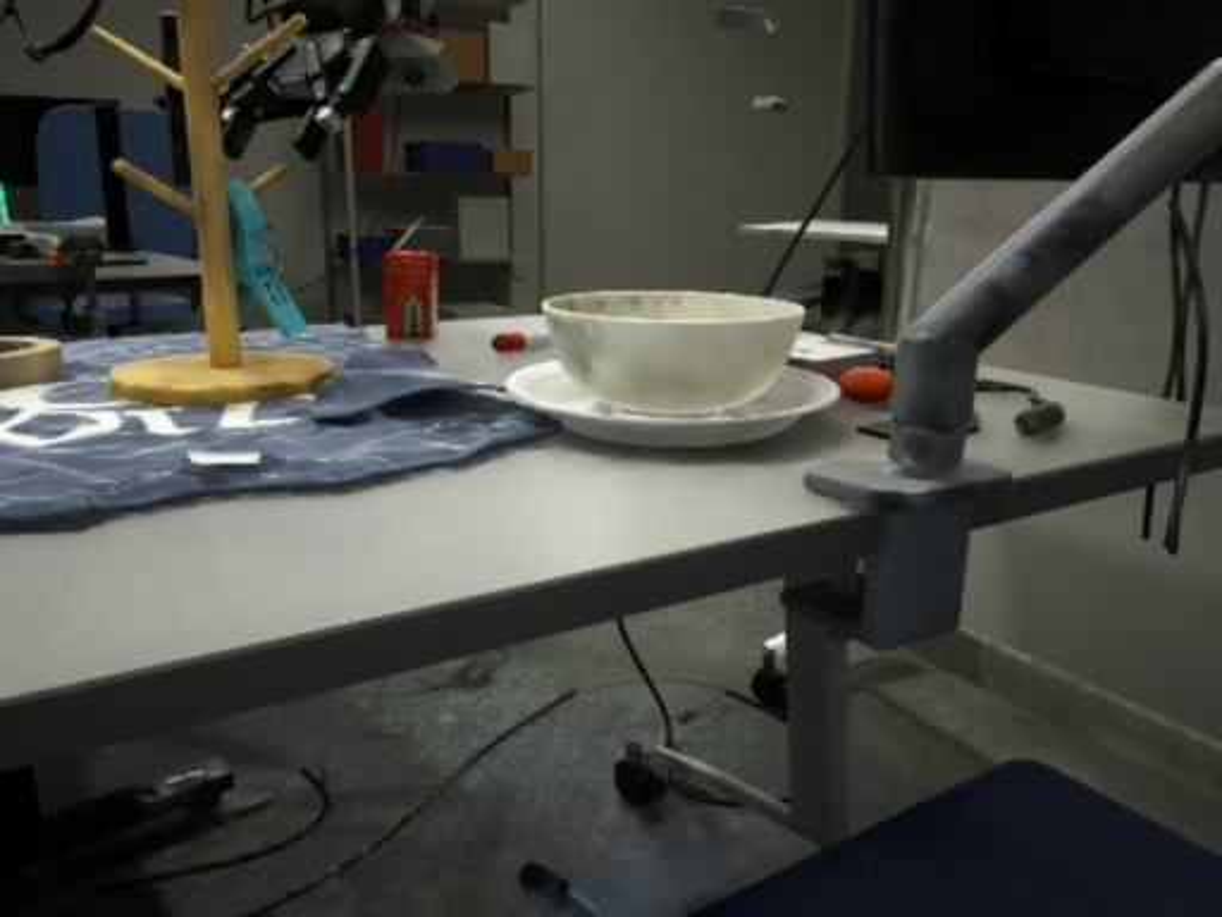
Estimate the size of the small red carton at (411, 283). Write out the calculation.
Real size ≈ 8.6 cm
Edge pixels: (411, 253), (411, 338)
Apparent size = 338 - 253 = 85 px
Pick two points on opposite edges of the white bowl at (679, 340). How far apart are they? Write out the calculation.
Real size ≈ 15.1 cm
Edge pixels: (556, 354), (790, 354)
Apparent size = 790 - 556 = 234 px
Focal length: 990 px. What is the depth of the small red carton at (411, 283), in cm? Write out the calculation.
Depth = focal length * real size / apparent size = 990 * 8.6 / 85 = 100.2 cm
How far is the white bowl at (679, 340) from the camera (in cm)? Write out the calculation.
Depth = focal length * real size / apparent size = 990 * 15.1 / 234 = 63.9 cm
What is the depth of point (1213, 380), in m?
1.276
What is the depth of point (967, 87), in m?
0.644
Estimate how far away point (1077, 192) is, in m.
0.494
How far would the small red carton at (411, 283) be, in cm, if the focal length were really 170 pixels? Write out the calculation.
Depth = focal length * real size / apparent size = 170 * 8.6 / 85 = 17.2 cm
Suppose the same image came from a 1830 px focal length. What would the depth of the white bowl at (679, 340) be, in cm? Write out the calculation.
Depth = focal length * real size / apparent size = 1830 * 15.1 / 234 = 118.1 cm
